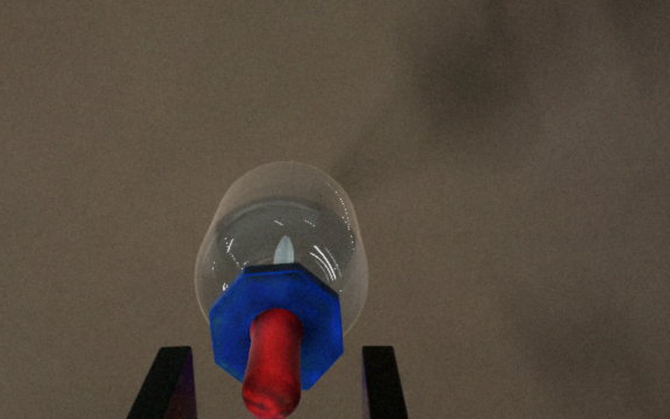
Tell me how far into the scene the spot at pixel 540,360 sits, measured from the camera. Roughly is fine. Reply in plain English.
The camera sees the spot at pixel 540,360 at a depth of 31 cm.
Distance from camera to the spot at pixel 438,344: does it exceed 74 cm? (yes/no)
No
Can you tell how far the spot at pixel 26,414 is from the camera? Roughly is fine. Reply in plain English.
The camera is separated from the spot at pixel 26,414 by 30 cm.
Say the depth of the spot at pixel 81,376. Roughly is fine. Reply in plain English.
Looking through the camera, the spot at pixel 81,376 is about 30 cm away.
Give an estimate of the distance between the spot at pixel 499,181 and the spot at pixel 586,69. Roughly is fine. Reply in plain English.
The spot at pixel 499,181 and the spot at pixel 586,69 sit about 5 cm from each other.
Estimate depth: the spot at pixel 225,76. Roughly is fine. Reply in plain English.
From the lens, the spot at pixel 225,76 is about 27 cm away.
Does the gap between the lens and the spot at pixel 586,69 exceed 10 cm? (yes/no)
Yes
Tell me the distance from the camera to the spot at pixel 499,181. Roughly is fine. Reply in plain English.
Looking through the camera, the spot at pixel 499,181 is about 29 cm away.
